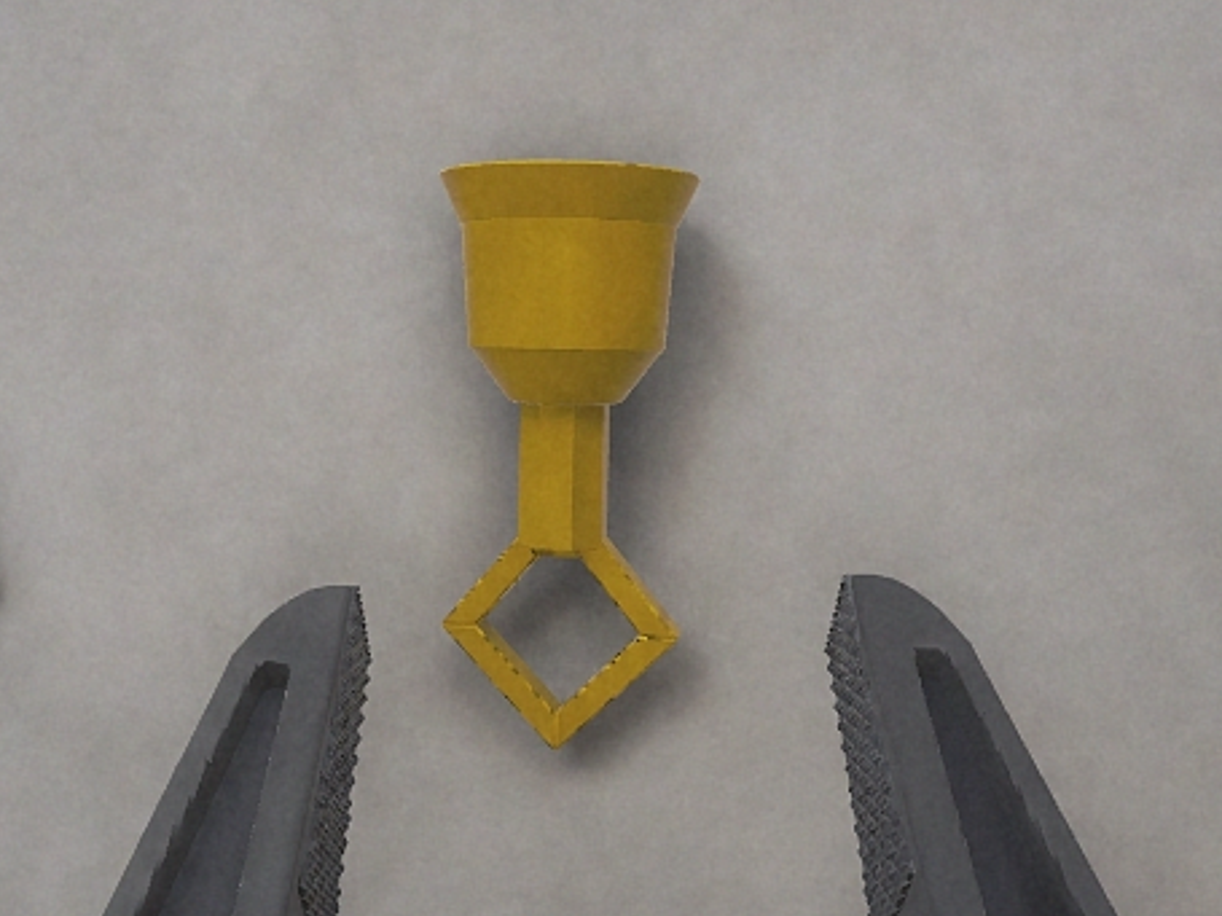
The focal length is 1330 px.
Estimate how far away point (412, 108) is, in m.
0.161
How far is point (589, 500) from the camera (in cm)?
13.9
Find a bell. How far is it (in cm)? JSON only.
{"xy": [573, 315], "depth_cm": 13.1}
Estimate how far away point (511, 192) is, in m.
0.130
